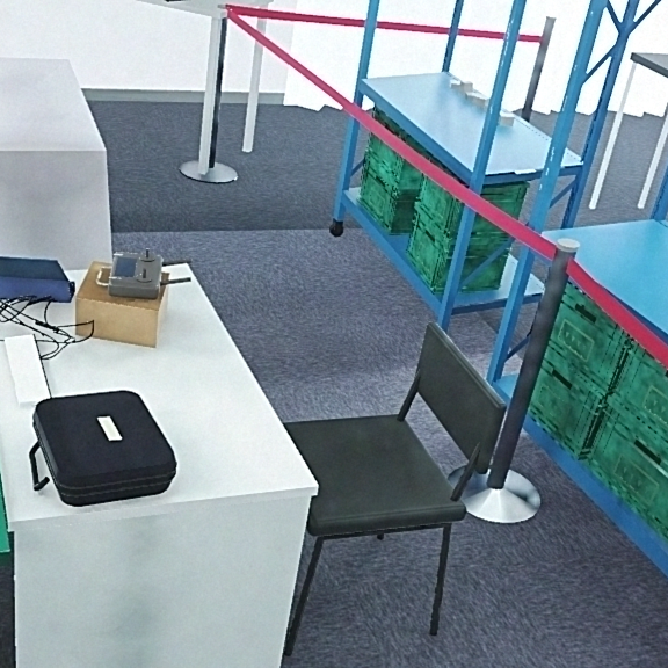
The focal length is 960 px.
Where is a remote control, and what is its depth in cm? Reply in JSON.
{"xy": [128, 270], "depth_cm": 237.4}
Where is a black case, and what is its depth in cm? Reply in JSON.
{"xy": [82, 435], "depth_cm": 187.5}
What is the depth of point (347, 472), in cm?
244.1
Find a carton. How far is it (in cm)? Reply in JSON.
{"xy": [136, 319], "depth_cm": 232.9}
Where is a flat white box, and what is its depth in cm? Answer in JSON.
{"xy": [22, 363], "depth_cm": 222.4}
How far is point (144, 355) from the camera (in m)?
2.330
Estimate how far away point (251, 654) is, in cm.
217.9
